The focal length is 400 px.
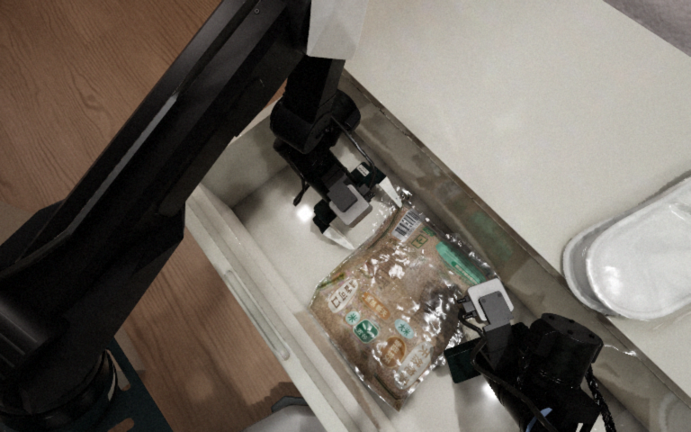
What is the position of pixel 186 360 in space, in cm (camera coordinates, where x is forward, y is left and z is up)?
(102.0, 41.0, -37.3)

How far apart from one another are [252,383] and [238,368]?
0.052 m

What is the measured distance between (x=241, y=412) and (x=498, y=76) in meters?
0.921

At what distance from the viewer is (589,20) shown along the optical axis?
518 mm

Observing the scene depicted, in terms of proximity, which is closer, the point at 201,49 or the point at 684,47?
the point at 201,49

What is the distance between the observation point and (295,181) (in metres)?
0.708

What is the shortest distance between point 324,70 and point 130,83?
1242 millimetres

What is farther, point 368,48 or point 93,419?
point 368,48

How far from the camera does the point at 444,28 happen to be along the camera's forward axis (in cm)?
53.7

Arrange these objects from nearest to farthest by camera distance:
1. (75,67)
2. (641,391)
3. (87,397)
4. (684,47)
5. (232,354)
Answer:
(87,397) < (641,391) < (684,47) < (232,354) < (75,67)

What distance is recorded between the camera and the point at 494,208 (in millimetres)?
443

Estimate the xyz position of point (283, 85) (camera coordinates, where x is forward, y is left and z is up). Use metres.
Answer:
(1.291, 0.201, 0.428)

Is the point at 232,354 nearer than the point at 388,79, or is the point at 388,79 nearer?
the point at 388,79

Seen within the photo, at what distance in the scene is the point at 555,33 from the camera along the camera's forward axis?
1.692 ft

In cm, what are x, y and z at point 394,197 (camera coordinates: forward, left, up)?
(62.8, -7.8, 2.9)

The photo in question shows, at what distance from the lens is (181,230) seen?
29.5 cm

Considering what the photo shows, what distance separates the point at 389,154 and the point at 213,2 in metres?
1.190

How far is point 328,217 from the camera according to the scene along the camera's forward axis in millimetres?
590

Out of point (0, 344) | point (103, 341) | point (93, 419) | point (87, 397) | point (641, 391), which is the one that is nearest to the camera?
point (0, 344)

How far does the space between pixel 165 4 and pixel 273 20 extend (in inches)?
59.31

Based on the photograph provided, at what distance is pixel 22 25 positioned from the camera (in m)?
1.513

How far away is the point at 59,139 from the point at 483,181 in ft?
4.631

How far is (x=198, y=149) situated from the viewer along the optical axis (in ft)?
0.879
